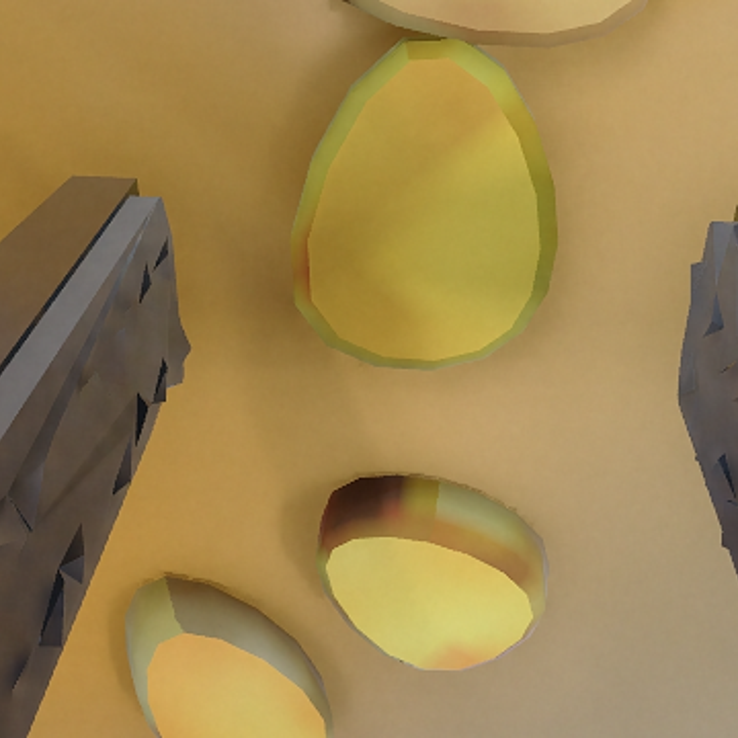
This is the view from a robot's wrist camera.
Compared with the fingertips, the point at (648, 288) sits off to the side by 0.02 meters to the right.
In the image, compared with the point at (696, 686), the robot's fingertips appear higher.
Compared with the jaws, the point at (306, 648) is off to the left.
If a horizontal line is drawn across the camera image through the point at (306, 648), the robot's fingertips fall above it.
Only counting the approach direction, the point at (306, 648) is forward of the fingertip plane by 0.02 meters.
